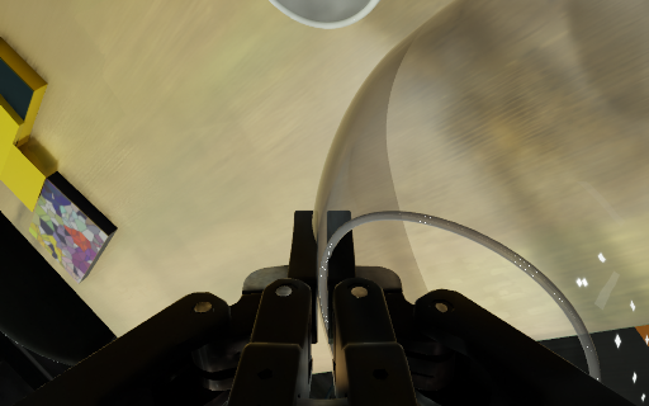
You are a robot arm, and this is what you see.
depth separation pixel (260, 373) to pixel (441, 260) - 400 mm
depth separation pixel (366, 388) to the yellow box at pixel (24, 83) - 566 mm
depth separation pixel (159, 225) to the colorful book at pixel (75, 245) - 130 mm
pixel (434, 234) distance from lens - 502 mm
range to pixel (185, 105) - 580 mm
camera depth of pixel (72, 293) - 1256 mm
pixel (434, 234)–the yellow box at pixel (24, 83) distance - 487 mm
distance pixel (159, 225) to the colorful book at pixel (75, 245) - 206 mm
